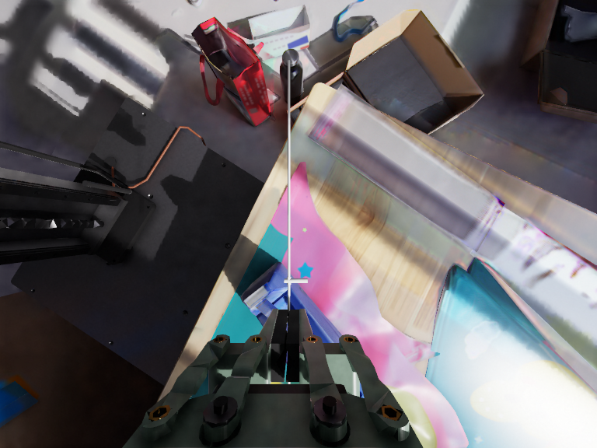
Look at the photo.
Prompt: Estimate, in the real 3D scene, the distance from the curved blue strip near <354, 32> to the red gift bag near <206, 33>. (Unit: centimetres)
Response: 58.7 centimetres.

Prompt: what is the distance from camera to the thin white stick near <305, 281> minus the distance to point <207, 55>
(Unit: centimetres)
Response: -52.7 centimetres.

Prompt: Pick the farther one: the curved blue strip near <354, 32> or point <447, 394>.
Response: The curved blue strip near <354, 32>.

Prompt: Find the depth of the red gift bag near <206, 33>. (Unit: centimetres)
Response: 64.0 centimetres.

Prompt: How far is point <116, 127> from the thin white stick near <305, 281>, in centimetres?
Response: 63.3 centimetres.

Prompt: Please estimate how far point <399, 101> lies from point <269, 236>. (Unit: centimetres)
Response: 75.5 centimetres.

